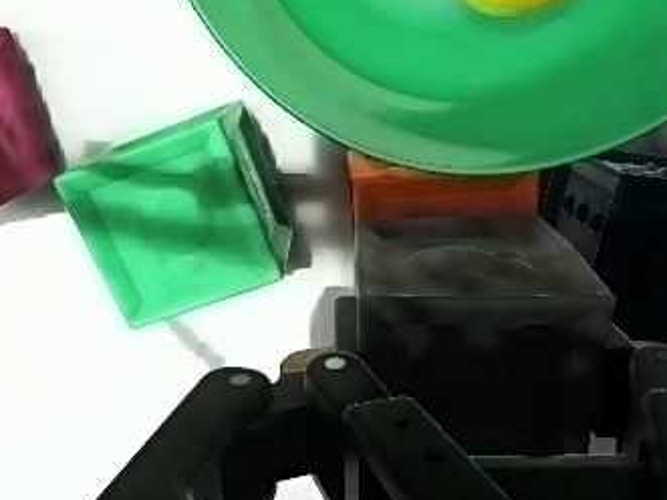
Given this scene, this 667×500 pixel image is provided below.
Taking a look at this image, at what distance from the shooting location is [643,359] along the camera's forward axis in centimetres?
12.1

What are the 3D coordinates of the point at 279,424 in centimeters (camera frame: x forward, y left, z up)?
(11.6, 1.1, -3.3)

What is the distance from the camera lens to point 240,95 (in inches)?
9.09

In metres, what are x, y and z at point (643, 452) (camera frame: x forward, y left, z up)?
(0.102, -0.050, -0.033)

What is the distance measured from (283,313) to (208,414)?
0.501 feet

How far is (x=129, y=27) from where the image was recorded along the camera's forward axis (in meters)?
0.223

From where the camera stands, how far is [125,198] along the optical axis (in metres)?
0.191

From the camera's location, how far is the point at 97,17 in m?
0.222

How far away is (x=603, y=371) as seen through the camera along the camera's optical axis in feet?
0.441

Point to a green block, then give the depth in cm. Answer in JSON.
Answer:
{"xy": [198, 212], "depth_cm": 19.2}

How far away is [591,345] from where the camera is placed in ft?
0.438

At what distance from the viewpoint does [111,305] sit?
10.10 inches
